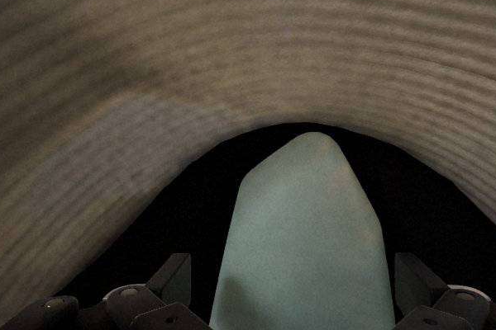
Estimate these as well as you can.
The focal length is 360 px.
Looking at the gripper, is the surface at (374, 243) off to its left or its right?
Right
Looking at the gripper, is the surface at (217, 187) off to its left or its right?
Left
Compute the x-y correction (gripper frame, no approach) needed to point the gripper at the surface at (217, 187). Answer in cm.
4.4 cm left, 2.9 cm up
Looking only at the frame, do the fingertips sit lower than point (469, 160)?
Yes
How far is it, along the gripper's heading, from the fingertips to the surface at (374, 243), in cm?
1.0 cm
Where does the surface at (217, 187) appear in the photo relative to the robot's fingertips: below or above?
Above
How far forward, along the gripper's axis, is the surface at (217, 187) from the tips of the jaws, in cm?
5.0 cm
